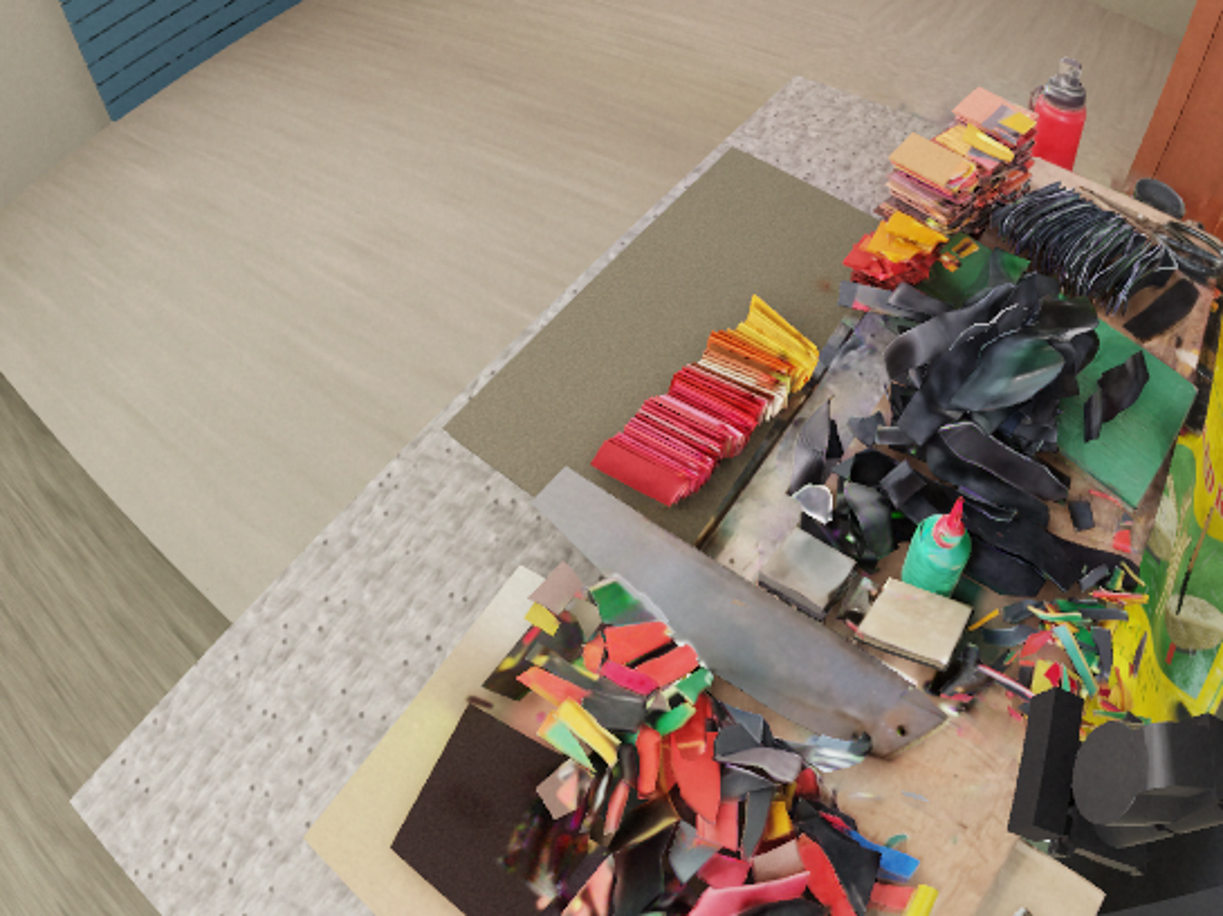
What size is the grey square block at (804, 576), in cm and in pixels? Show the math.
Physical span: about 6.2 cm
Endpoints: (790, 603), (824, 543)
Span in pixels = sqrt((824 - 790)^2 + (603 - 543)^2) = 69 px
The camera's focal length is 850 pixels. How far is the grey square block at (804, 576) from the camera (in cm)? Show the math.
Depth = focal length * physical span / span in pixels = 850 * 6.2 / 69 = 76.4 cm
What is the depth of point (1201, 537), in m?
0.832
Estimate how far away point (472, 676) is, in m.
0.742
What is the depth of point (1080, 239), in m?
0.937
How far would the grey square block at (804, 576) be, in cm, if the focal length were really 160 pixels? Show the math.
Depth = focal length * physical span / span in pixels = 160 * 6.2 / 69 = 14.4 cm
